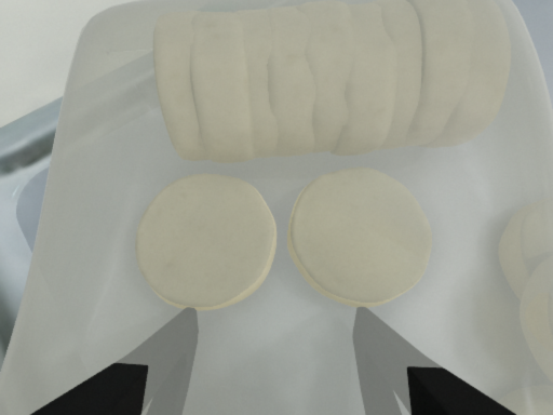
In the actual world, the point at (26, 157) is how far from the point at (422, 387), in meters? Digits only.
0.171
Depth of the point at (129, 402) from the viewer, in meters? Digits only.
0.062
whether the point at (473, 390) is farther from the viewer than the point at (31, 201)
No.
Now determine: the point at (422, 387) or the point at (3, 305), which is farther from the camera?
point at (3, 305)
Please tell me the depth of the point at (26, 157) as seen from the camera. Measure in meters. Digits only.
0.138
